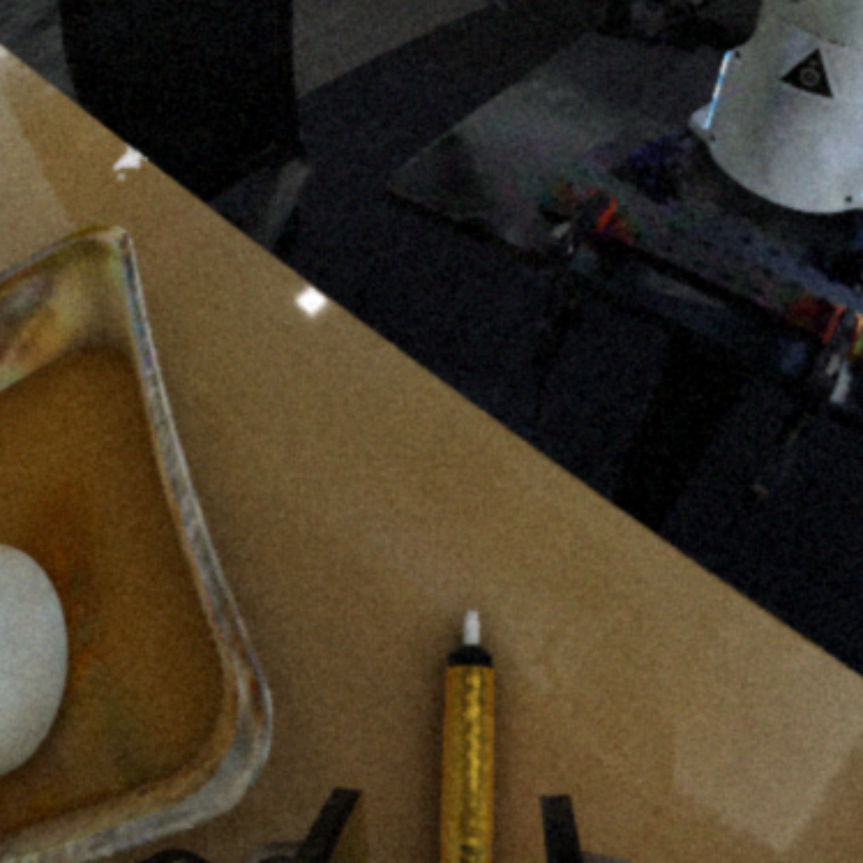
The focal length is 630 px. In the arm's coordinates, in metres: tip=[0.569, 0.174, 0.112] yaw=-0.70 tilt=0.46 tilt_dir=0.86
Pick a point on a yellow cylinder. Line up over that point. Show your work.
Yellow cylinder: at (469, 850)
Spot straight below the gripper: (469, 804)
Offset right in the image ≈ 0.000 m
Offset up in the image ≈ -0.018 m
Image right, in the arm's axes = (cos(yaw), sin(yaw)) = (cos(-0.70), sin(-0.70)) = (0.765, -0.644)
Image up, in the arm's axes = (-sin(yaw), cos(yaw)) = (0.644, 0.765)
Move = offset right × image right + offset up × image up = 0.000 × (0.765, -0.644) + (-0.018) × (0.644, 0.765) = (-0.012, -0.014) m
Target = tip + move = (0.569, 0.174) + (-0.012, -0.014) = (0.557, 0.160) m
Distance to move = √((-0.012)² + (-0.014)²) = 0.018 m
Lined up already (within 0.02 m)? 0.018 < 0.02, so yes
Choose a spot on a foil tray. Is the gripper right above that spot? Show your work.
Foil tray: at (84, 425)
Spot straight below the gripper: (469, 804)
Offset right in the image ≈ -0.224 m
Offset up in the image ≈ 0.165 m
Image right, in the arm's axes = (cos(yaw), sin(yaw)) = (cos(-0.70), sin(-0.70)) = (0.765, -0.644)
Image up, in the arm's axes = (-sin(yaw), cos(yaw)) = (0.644, 0.765)
Move = offset right × image right + offset up × image up = -0.224 × (0.765, -0.644) + 0.165 × (0.644, 0.765) = (-0.065, 0.270) m
Target = tip + move = (0.569, 0.174) + (-0.065, 0.270) = (0.504, 0.444) m
Distance to move = √((-0.065)² + 0.270²) = 0.278 m
Lined up (within 0.02 m)? 0.278 ≥ 0.02, so no
